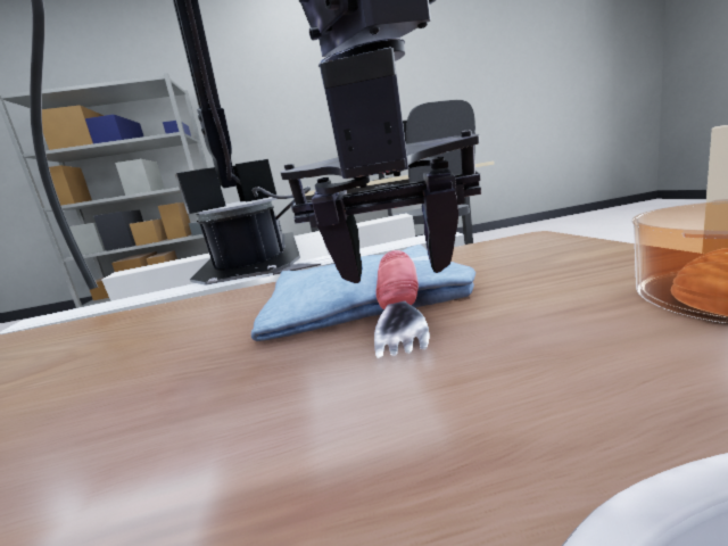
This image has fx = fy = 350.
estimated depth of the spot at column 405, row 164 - 14.6 cm
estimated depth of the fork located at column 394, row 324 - 18.3 cm
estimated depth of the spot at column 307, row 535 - 8.5 cm
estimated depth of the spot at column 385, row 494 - 9.3 cm
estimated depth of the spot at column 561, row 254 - 28.5 cm
